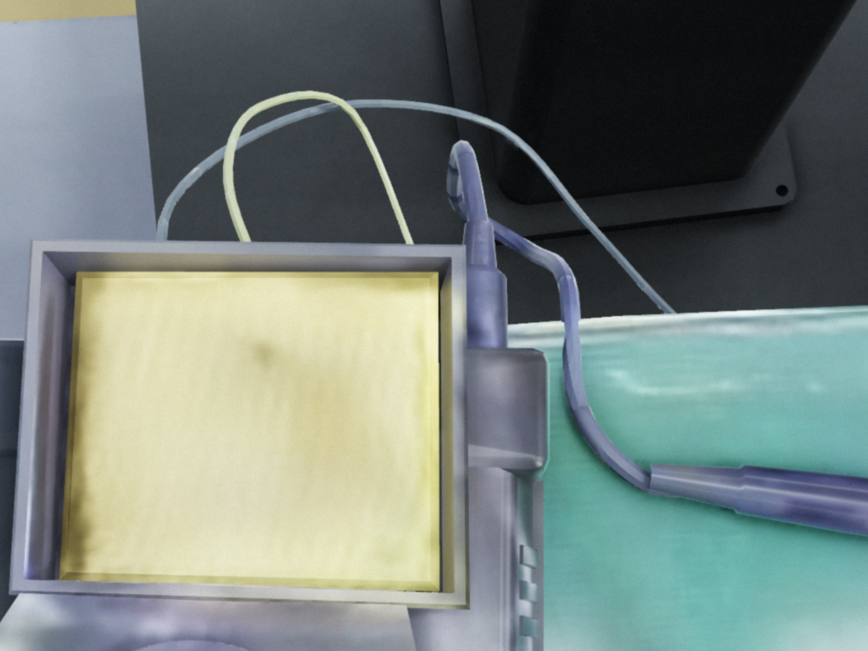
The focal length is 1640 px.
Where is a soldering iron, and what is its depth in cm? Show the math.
Location: (819, 509)
Edge pixels: (756, 516), (763, 466)
Size in the image = sqrt((763 - 756)**2 + (516 - 466)**2) = 50 px
Actual size ~ 1.1 cm
Depth = focal length * actual size / size in the image = 1640 * 1.1 / 50 = 36.1 cm
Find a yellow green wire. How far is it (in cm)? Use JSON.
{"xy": [229, 176], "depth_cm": 39.9}
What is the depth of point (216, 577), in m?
0.276
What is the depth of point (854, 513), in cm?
36.0
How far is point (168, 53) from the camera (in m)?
0.930
